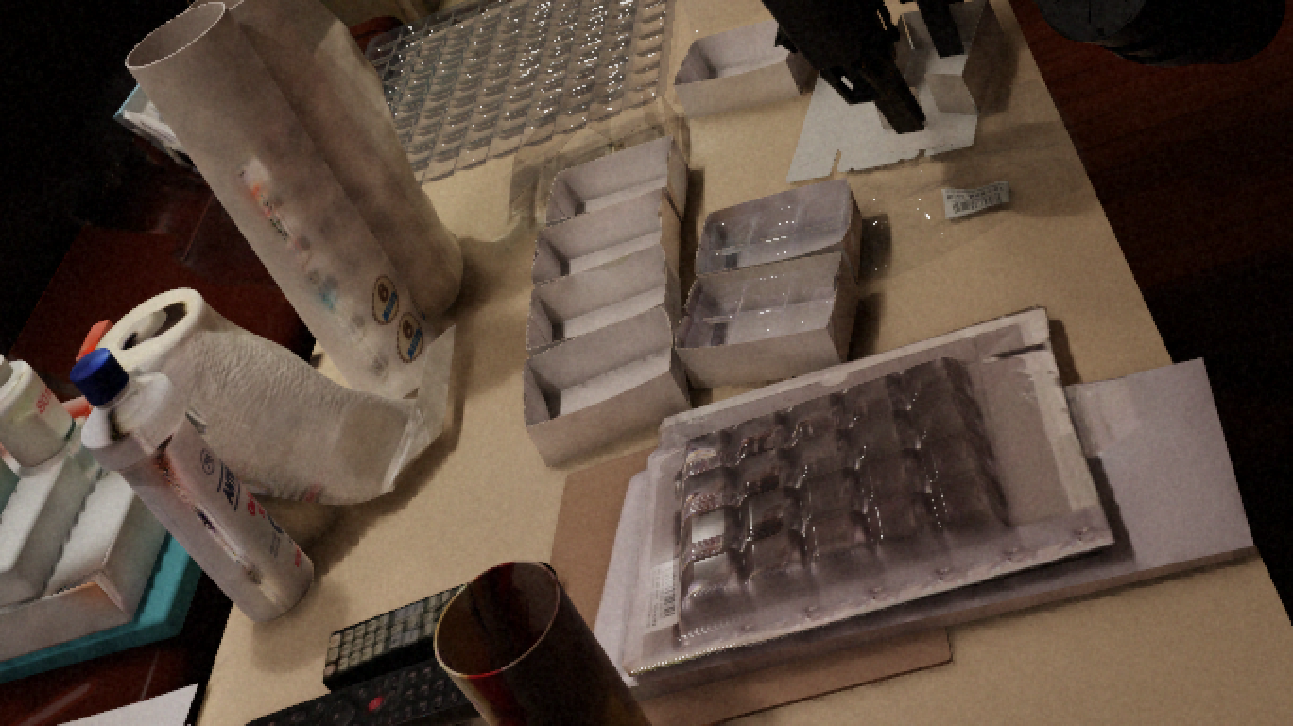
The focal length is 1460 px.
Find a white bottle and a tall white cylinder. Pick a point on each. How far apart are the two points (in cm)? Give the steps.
White bottle: at (267, 560), depth ~ 108.6 cm
Tall white cylinder: at (231, 118), depth ~ 113.9 cm
Difference in the image plane ~ 33.4 cm
Depth difference = 113.9 - 108.6 = 5.3 cm
Distance = sqrt(difference in the image plane**2 + depth difference**2) = sqrt(33.4**2 + 5.3**2) = 33.8 cm
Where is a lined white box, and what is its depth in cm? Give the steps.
Pixel: (851, 246)
Opposite edges: (703, 225), (861, 231)
Apparent size = sqrt((861 - 703)**2 + (231 - 225)**2) = 158 px
Real size ~ 13.2 cm
Depth = focal length * real size / apparent size = 1460 * 13.2 / 158 = 122.0 cm
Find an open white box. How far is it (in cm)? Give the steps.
Pixel: (613, 297)
Opposite edges: (529, 309), (680, 288)
Apparent size = sqrt((680 - 529)**2 + (309 - 288)**2) = 152 px
Real size ~ 13.0 cm
Depth = focal length * real size / apparent size = 1460 * 13.0 / 152 = 124.9 cm
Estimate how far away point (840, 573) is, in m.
0.852
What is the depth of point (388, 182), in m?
1.309
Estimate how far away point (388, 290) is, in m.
1.248
